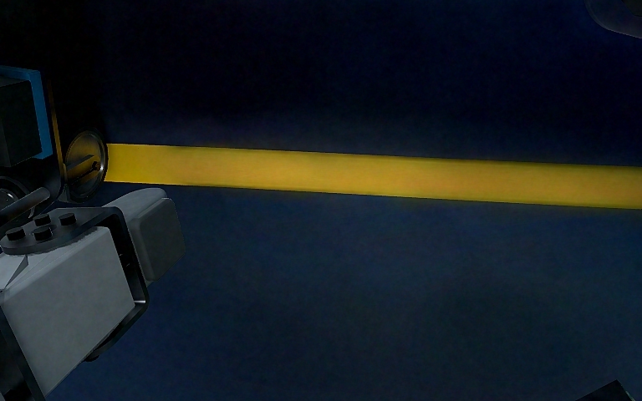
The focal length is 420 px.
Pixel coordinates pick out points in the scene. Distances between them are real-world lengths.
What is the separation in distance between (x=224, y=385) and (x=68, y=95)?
0.870 m

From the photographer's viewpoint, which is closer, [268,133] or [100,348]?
[100,348]

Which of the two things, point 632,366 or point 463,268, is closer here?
point 463,268

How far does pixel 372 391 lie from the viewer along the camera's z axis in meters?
1.183

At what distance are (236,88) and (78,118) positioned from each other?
1.206ft

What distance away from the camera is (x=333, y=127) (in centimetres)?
87.4

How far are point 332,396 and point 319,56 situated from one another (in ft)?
3.031

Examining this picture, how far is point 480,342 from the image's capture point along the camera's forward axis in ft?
3.518

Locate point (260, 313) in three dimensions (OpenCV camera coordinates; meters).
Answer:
(-0.158, 0.295, 1.106)

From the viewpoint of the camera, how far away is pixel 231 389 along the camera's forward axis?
1.240m

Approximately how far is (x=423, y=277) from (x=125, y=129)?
2.474 feet

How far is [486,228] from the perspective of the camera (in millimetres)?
935

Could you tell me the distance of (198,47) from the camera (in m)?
0.833

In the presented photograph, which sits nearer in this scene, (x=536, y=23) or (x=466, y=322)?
(x=536, y=23)

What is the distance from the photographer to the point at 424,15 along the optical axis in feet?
2.521

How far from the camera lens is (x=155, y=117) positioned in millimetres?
905

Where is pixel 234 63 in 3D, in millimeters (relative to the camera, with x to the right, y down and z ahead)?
(-171, -271, 840)

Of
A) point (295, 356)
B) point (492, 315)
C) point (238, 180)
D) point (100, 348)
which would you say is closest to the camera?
point (100, 348)

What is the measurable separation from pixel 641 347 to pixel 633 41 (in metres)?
0.732

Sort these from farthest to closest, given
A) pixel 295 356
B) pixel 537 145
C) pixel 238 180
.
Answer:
pixel 295 356
pixel 238 180
pixel 537 145

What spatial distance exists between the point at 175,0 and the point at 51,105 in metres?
0.316

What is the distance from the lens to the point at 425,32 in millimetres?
780

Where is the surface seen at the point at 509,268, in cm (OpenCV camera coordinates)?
(43.2, 15.6, 97.2)
